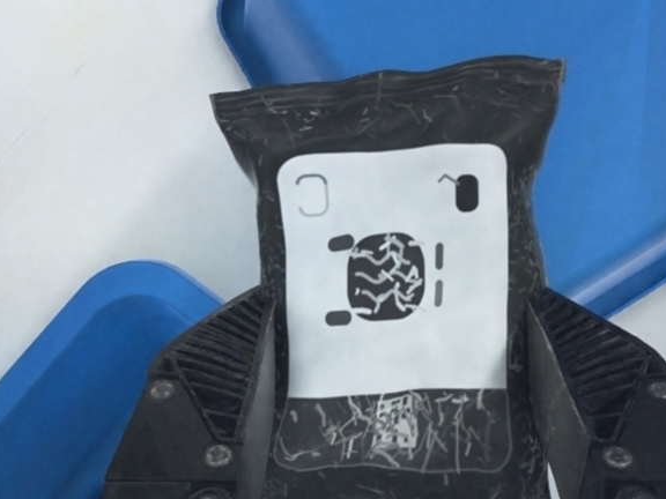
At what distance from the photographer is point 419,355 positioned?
0.172 metres

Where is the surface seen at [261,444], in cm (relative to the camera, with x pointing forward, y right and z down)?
(15.2, -1.6, 4.4)

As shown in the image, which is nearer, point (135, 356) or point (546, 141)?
point (546, 141)

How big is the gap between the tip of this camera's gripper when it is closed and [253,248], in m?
0.151

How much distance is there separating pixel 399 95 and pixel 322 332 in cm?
6.5

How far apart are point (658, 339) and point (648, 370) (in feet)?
0.617

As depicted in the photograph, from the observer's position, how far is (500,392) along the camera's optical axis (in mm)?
169

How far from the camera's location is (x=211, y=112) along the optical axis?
34.5cm

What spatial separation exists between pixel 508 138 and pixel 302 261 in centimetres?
6.1

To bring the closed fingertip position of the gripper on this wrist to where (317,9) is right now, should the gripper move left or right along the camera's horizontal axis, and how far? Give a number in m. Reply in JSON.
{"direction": "left", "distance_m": 0.025}

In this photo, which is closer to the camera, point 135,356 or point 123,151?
point 135,356

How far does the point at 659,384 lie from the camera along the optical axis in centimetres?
14.1

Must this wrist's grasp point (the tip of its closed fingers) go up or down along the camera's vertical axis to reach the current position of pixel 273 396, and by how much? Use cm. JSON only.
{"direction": "down", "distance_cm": 2.1}

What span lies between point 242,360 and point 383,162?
60 mm

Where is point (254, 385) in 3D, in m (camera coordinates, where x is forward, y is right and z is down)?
(0.146, -0.017, 0.029)

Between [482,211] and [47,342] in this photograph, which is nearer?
[482,211]

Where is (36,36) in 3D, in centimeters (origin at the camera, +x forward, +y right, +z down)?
(35.4, -15.2, -10.9)

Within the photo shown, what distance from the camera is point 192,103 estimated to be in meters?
0.346

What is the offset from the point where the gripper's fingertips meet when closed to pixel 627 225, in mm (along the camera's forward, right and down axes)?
(54, 91, -25)

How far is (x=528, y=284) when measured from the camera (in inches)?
6.81

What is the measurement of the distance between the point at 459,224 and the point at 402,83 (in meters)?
0.040

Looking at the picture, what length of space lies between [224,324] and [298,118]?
0.183 ft

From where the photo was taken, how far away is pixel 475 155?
0.168m

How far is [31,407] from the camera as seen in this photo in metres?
0.256

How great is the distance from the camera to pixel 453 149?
6.62 inches

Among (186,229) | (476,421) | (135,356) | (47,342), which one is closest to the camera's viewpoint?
(476,421)

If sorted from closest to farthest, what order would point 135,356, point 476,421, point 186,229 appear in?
point 476,421, point 135,356, point 186,229
